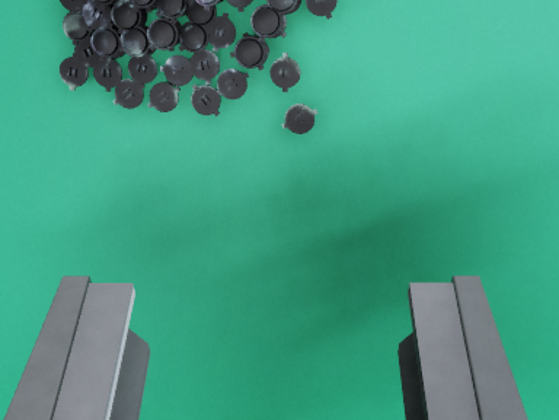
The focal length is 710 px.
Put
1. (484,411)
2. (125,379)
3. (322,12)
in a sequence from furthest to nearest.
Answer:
1. (322,12)
2. (125,379)
3. (484,411)

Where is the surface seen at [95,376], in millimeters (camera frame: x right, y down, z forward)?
(-28, 26, 111)

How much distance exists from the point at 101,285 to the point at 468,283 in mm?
63

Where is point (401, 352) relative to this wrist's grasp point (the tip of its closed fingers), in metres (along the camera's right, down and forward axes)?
(0.024, 0.008, 0.001)

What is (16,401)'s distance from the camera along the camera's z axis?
0.107 meters

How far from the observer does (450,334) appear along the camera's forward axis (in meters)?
0.115

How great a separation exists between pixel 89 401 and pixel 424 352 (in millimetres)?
52

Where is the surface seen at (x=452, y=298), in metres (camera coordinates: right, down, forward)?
(0.029, 0.015, 0.120)

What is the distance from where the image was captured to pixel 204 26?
0.264 m

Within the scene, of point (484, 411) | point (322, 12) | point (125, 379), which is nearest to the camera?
point (484, 411)

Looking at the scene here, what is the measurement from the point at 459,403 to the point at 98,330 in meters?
0.058

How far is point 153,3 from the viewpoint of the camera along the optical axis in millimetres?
254

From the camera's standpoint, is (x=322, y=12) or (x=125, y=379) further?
(x=322, y=12)

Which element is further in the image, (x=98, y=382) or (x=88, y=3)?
(x=88, y=3)

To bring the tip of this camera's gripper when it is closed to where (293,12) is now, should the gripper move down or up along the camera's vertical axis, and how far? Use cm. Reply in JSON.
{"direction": "up", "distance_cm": 9.0}

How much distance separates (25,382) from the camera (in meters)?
0.110

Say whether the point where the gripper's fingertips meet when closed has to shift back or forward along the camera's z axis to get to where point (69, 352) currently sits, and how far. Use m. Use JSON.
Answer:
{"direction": "back", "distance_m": 0.019}

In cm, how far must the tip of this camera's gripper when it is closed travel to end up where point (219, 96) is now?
15.3

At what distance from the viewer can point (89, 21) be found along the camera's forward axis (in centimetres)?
26.5

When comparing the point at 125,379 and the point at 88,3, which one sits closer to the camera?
the point at 125,379

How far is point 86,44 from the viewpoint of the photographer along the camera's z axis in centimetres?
27.3

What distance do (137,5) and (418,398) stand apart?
18.3 cm

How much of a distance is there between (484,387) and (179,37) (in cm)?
19.5

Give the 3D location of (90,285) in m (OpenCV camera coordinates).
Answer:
(-0.032, 0.013, 0.124)

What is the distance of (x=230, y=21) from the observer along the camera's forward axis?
0.262m

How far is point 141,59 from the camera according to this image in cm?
27.2
